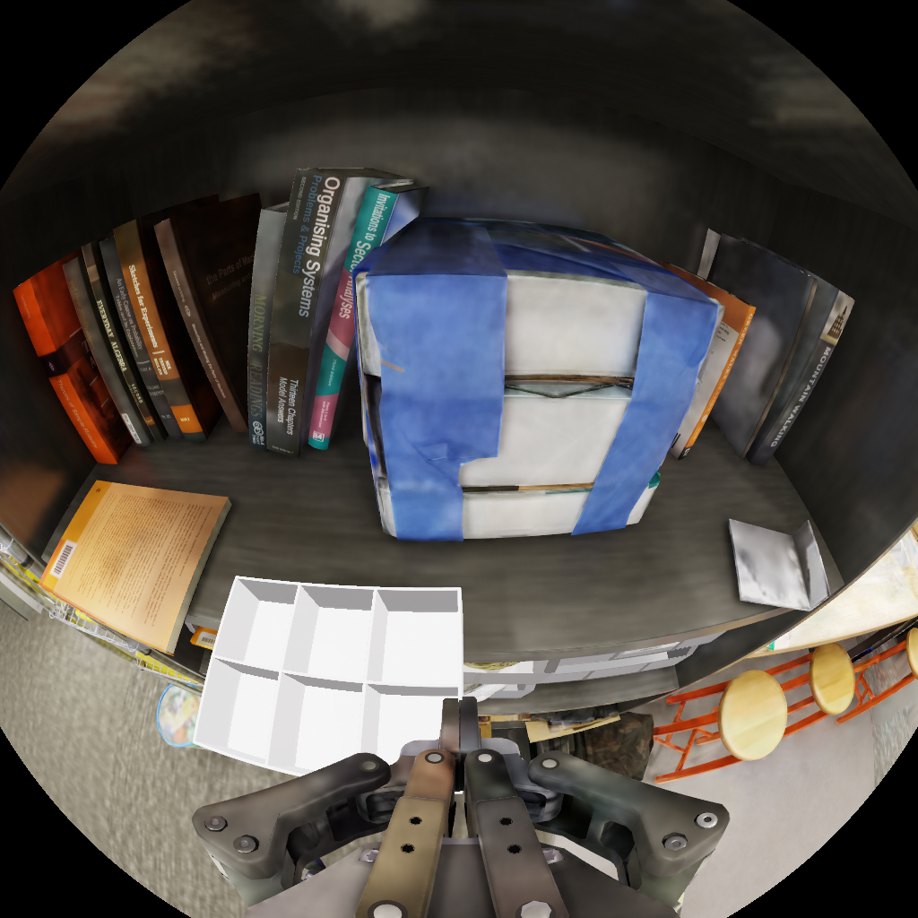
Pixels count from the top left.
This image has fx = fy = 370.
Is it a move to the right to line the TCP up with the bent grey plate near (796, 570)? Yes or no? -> yes
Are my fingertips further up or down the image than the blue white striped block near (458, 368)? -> down
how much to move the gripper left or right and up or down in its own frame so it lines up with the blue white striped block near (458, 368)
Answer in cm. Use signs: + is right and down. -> -0.1, -15.4
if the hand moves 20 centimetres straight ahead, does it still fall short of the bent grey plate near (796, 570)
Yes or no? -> no
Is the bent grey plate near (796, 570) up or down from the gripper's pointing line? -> up
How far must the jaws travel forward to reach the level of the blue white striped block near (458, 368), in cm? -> 3.7
